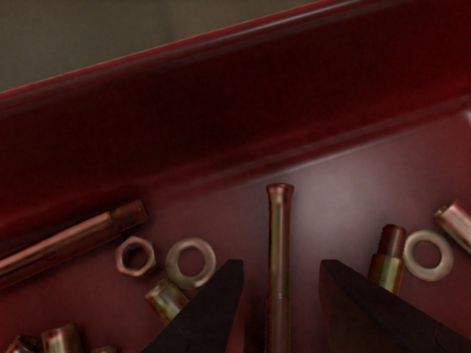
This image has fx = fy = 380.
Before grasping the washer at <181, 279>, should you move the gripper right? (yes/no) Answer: no
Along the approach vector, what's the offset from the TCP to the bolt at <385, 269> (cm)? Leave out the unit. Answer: 1.0
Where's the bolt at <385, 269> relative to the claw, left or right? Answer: right
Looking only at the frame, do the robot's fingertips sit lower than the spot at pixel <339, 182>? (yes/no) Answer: yes
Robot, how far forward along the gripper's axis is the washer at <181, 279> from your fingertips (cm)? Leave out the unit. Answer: 1.4
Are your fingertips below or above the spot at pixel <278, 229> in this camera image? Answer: below
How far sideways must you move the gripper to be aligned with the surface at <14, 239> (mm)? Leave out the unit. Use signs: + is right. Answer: -82
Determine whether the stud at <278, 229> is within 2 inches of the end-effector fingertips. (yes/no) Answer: yes
